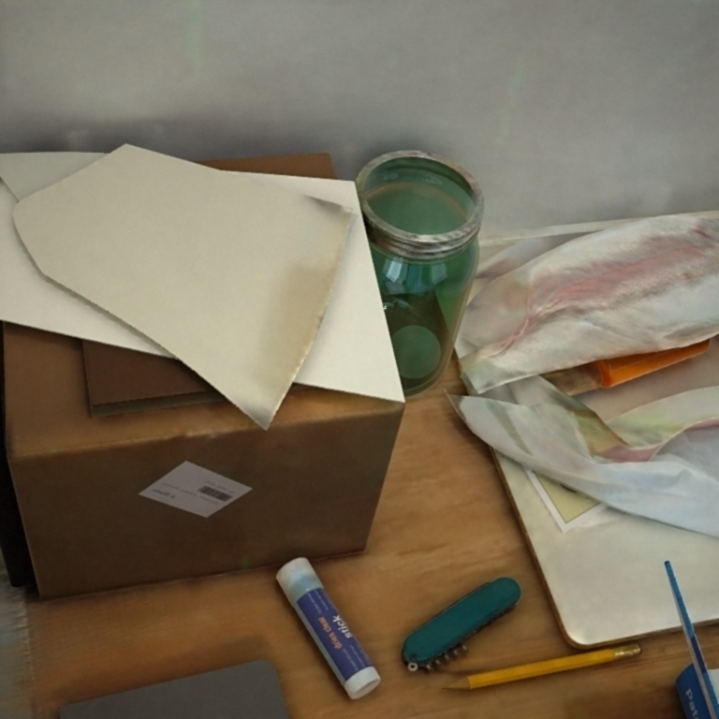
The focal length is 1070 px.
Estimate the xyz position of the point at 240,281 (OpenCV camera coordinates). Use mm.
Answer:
(-67, -44, 602)

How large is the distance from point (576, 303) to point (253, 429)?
0.32 m

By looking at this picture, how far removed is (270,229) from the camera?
0.63m

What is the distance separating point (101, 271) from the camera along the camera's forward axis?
596mm

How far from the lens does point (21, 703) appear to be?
24.77 inches

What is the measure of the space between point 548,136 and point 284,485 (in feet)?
1.11

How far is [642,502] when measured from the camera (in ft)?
2.42

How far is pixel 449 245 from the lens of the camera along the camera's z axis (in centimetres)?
68.2

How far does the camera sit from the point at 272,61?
669 mm

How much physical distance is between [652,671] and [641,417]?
17.0 cm

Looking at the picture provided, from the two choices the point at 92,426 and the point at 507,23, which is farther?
the point at 507,23

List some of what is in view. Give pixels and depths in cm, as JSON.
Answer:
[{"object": "teal pocket knife", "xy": [472, 616], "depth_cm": 68.2}, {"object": "white bag", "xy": [552, 301], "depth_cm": 78.9}, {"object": "paper", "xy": [196, 286], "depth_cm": 59.6}, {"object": "dark brown slab", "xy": [112, 391], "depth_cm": 55.1}, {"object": "glue stick", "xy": [315, 607], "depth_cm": 66.5}]

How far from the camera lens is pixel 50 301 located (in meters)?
0.58

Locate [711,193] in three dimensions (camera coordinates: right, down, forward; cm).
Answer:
(28.8, -13.6, 87.8)

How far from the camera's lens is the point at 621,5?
0.70 metres

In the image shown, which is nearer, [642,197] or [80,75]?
[80,75]

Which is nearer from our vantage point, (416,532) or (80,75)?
(80,75)

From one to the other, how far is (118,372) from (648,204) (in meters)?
0.49
